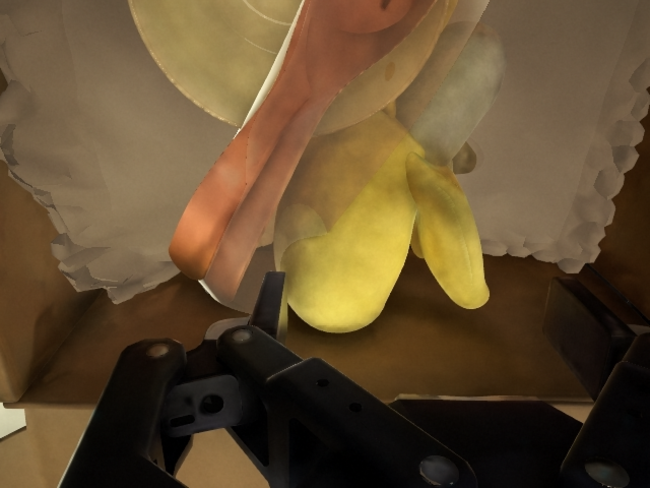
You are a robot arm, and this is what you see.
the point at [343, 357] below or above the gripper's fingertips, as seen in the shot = below
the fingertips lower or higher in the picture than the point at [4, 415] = higher
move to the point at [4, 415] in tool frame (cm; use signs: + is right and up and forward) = -21.6, -11.9, 6.5
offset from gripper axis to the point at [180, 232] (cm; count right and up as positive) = -8.6, 1.1
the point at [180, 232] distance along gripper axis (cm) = 1.8
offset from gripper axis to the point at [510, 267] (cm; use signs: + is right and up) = 5.7, -2.0
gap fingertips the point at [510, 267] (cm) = 8.2
